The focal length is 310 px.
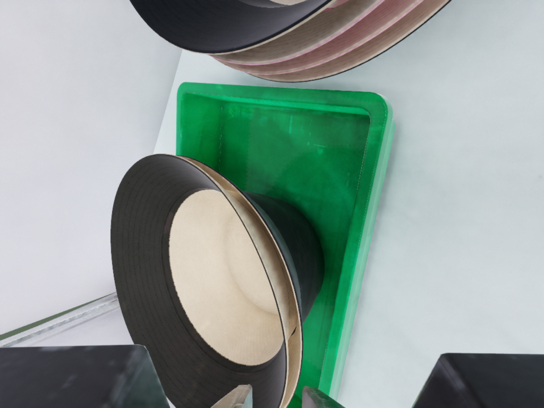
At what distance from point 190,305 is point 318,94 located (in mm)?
274

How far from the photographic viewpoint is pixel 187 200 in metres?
0.33

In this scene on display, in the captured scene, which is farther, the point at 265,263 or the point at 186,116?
the point at 186,116

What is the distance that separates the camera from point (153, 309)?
358mm

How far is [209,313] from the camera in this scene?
14.56 inches

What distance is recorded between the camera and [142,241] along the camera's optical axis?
0.35m

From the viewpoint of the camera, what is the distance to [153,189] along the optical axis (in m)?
0.31

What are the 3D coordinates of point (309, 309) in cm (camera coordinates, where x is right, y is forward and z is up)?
(3.6, 29.7, -10.0)

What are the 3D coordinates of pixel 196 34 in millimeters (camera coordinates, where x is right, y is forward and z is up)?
(-41, 171, 93)

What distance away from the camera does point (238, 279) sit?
40.2 centimetres

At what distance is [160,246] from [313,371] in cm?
23.3

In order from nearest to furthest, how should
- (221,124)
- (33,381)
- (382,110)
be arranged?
1. (33,381)
2. (382,110)
3. (221,124)

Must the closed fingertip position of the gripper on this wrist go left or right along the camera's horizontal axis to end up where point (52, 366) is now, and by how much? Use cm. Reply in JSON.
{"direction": "left", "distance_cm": 2.3}

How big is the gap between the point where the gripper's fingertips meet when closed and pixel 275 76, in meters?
0.17

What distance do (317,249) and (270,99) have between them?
0.15 meters

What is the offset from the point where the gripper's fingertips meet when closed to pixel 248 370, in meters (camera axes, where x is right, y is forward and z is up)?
(-0.024, 0.170, -0.086)

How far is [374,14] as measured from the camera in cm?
16.0

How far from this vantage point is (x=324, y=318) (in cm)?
34.9

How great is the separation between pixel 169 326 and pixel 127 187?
16.4 centimetres

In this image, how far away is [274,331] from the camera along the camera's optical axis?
33.2 cm

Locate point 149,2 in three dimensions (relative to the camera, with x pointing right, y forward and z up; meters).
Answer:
(-0.074, 0.188, 0.121)

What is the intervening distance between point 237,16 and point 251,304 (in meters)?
0.31

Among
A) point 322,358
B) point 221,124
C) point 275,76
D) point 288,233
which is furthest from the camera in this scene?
point 221,124

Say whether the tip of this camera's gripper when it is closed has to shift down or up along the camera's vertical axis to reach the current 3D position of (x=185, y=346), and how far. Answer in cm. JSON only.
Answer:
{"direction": "down", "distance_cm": 8.5}

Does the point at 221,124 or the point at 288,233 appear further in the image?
the point at 221,124

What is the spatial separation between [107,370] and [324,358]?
28.8 centimetres

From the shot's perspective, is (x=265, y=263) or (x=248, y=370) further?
(x=248, y=370)
